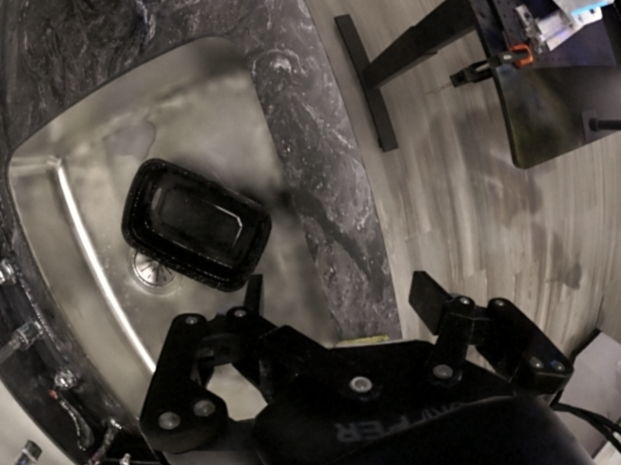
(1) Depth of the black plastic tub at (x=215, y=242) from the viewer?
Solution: About 0.465 m.
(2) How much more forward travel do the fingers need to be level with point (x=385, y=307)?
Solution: About 0.148 m.
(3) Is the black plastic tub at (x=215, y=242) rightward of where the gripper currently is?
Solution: No.
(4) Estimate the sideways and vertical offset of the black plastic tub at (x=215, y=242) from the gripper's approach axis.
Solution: 0.138 m to the left, 0.073 m down.
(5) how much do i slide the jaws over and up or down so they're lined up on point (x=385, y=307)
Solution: 0.100 m to the right, 0.114 m down.
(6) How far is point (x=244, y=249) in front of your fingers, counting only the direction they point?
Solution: About 0.289 m.
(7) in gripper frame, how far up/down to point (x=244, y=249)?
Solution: 0.084 m down.
